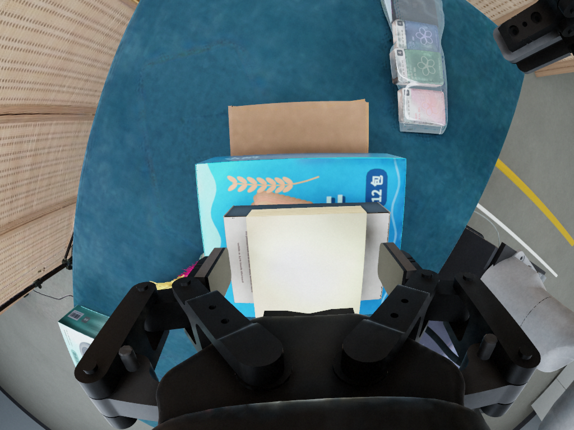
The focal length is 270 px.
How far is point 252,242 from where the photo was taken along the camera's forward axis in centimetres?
15.8

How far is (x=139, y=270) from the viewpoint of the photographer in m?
0.463

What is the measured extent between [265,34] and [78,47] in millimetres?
728

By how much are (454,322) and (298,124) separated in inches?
7.81

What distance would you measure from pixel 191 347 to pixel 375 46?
664 millimetres

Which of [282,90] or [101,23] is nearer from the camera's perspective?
[282,90]

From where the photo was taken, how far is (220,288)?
130 millimetres

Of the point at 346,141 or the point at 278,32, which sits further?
the point at 278,32

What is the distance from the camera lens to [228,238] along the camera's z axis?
6.98 inches

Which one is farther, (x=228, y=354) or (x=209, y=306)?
(x=209, y=306)

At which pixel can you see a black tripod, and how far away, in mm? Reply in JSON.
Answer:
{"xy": [66, 265], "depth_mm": 1033}

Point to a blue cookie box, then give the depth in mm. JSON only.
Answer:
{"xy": [264, 177], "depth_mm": 196}

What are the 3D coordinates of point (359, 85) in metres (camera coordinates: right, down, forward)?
(0.108, -0.193, 0.362)

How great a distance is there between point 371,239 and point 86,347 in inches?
25.05

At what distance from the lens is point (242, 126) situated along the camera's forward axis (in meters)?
0.236

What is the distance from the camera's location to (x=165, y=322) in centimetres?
10.1

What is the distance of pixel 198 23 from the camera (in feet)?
1.115

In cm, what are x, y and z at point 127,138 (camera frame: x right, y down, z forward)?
(-27.2, -13.2, 39.4)

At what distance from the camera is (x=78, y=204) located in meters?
0.432

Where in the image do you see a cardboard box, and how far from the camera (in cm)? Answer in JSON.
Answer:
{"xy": [340, 120], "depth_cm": 23.1}
